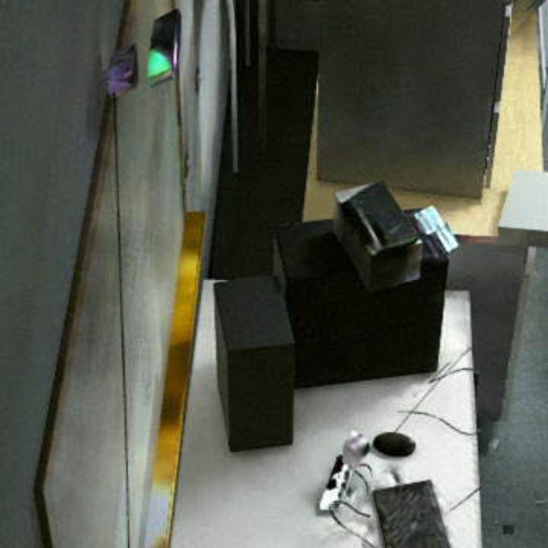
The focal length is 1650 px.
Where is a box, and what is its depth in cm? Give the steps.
Pixel: (388, 262)
Opposite edges: (349, 188), (404, 282)
Span in pixels = √((404 - 349)² + (282 - 188)²) = 109 px
Physical span ≈ 26.6 cm
Distance from the camera = focal length × physical span / span in pixels = 1650 × 26.6 / 109 = 402.7 cm
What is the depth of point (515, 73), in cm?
482.0
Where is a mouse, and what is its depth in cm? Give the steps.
Pixel: (402, 442)
Opposite edges: (373, 445), (415, 445)
Span in pixels = 415 - 373 = 42 px
Physical span ≈ 10.4 cm
Distance from the camera = focal length × physical span / span in pixels = 1650 × 10.4 / 42 = 408.6 cm
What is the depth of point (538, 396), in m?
5.111
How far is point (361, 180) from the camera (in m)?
4.486
